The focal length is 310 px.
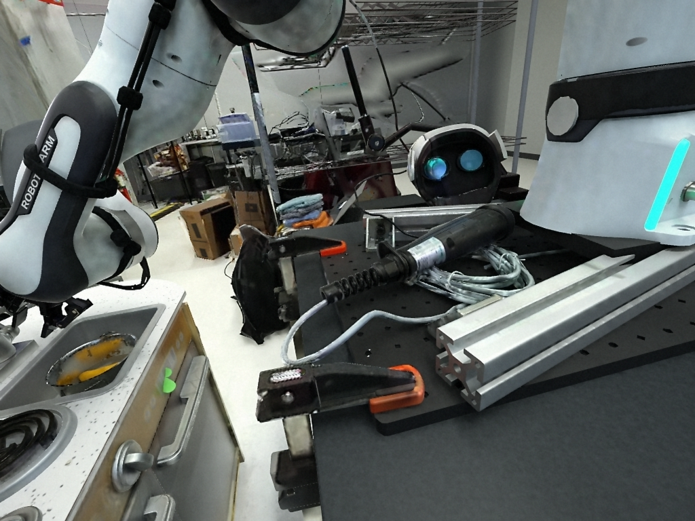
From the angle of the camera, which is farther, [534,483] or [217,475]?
[217,475]

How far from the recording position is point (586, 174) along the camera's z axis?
0.953ft

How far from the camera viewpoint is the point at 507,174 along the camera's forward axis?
2.118 feet

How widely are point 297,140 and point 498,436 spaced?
162.3cm

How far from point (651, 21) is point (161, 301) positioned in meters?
0.825

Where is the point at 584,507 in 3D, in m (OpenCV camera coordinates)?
(0.117, 0.122, 0.152)

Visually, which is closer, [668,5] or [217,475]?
[668,5]

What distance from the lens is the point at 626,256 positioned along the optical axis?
0.882 ft

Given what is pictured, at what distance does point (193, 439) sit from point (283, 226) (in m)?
0.979

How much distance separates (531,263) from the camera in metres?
0.356

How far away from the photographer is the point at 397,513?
0.515 feet

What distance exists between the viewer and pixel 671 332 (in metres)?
0.238

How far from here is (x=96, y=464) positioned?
35.1 cm

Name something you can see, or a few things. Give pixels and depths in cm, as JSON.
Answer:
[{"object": "oven knob", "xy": [134, 456], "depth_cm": 38.8}, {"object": "open carton", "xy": [208, 228], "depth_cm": 233.5}, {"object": "headset", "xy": [443, 179], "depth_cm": 55.0}, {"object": "grey cable", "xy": [505, 267], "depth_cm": 31.5}]

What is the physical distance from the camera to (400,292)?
328mm

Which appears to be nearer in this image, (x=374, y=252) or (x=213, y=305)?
(x=374, y=252)

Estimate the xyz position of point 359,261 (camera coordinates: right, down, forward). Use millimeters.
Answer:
(16, 1, 408)

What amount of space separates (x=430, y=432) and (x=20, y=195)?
0.434 meters
